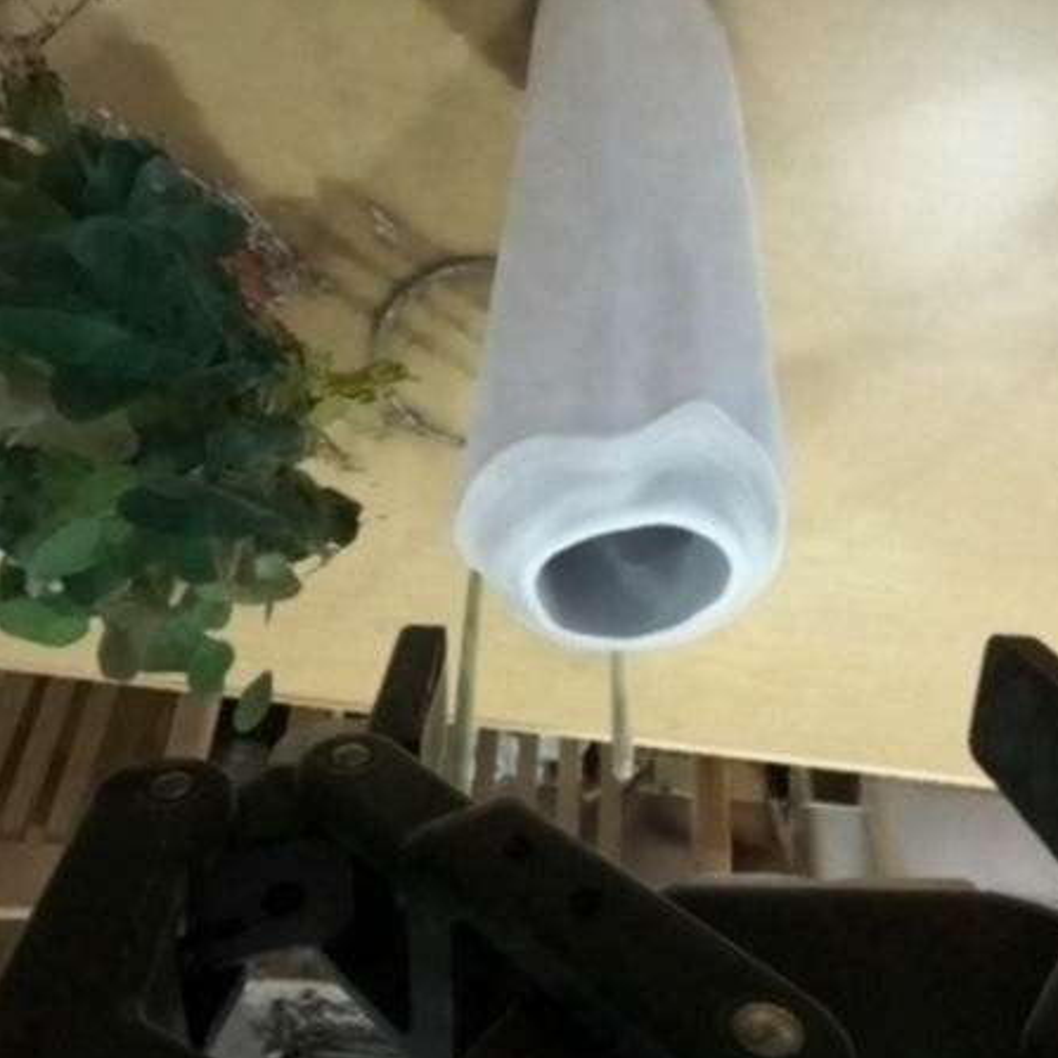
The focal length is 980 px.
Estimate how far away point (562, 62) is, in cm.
31.4
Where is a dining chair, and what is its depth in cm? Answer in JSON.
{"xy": [10, 886], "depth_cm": 90.0}
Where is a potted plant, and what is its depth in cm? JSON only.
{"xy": [34, 304], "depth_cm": 25.1}
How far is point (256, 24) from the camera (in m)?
0.40
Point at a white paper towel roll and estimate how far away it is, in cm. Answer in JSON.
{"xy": [671, 415], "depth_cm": 19.7}
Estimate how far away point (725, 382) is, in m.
0.21
